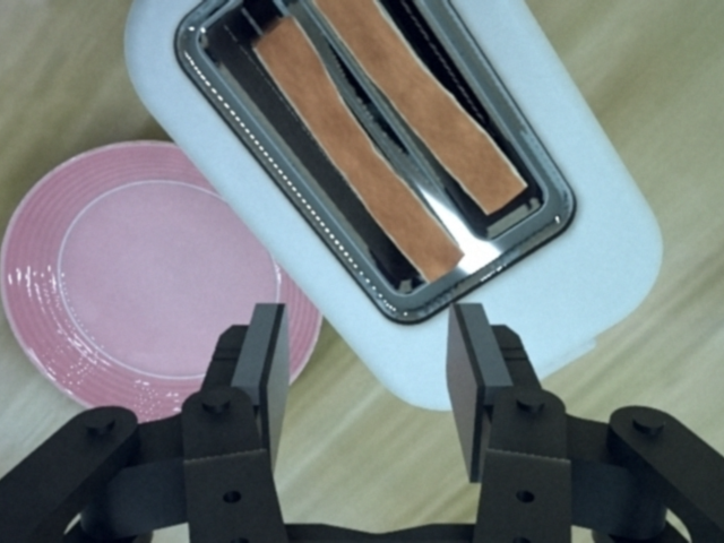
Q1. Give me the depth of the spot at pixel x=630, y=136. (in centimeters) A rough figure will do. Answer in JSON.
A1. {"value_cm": 45}

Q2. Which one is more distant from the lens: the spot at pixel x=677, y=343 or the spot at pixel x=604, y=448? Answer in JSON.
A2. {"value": "spot at pixel x=677, y=343"}

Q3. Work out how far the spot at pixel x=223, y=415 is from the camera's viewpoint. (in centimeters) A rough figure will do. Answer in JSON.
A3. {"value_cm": 13}

